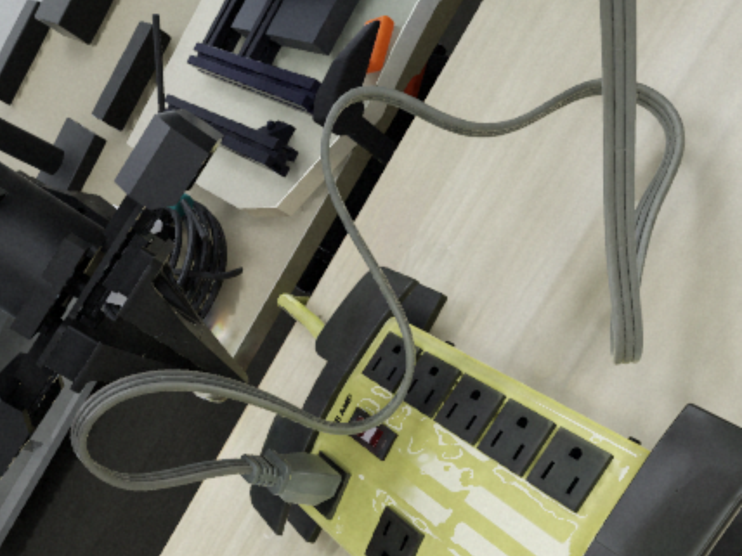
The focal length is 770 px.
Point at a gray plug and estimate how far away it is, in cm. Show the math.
Location: (314, 480)
Edge pixels: (285, 500), (292, 454)
Span in the image = √((292 - 285)² + (500 - 454)²) = 47 px
Physical span ≈ 2.4 cm
Distance = focal length × physical span / span in the image = 770 × 2.4 / 47 = 39.3 cm
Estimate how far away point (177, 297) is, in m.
0.373
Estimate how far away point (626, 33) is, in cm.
22.8
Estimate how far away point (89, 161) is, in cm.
90.3
